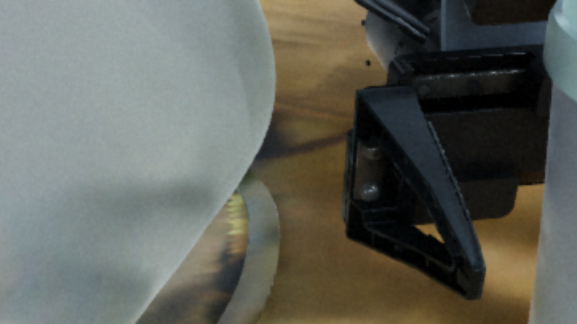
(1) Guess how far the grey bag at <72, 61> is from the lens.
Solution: Around 33.9 centimetres
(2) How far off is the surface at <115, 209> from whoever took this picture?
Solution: Around 33.3 centimetres
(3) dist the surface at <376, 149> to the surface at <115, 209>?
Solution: Around 10.2 centimetres
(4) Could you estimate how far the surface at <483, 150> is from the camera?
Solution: Around 36.4 centimetres
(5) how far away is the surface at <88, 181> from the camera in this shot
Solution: Around 32.4 centimetres
